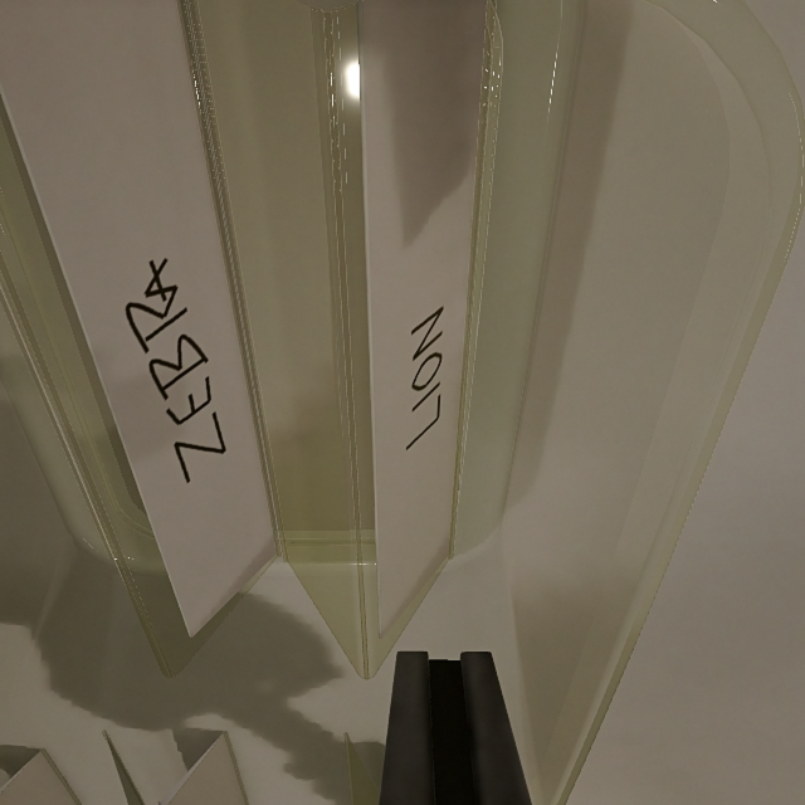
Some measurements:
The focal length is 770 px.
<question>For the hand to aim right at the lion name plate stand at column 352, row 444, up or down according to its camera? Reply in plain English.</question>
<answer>For the jaws to point directly at the lion name plate stand, the camera frame direction is up.</answer>
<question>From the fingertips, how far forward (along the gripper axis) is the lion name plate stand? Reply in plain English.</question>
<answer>The approach depth from the fingertips to the lion name plate stand is about 70 mm.</answer>
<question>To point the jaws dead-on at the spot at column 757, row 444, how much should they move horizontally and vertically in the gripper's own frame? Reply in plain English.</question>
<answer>Aligning the claw with the spot at column 757, row 444 in the gripper frame takes 108 mm to the right and 19 mm down.</answer>
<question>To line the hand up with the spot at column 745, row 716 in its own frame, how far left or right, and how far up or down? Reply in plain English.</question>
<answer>In the gripper frame, pointing the fingers straight at the spot at column 745, row 716 calls for a shift of 161 mm to the right and 197 mm down.</answer>
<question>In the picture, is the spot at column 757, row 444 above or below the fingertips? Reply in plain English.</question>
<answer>The spot at column 757, row 444 appears above the fingertips in the picture.</answer>
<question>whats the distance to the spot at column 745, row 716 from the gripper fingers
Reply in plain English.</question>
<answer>Measured at the fingertips, my distance to the spot at column 745, row 716 is 326 mm.</answer>
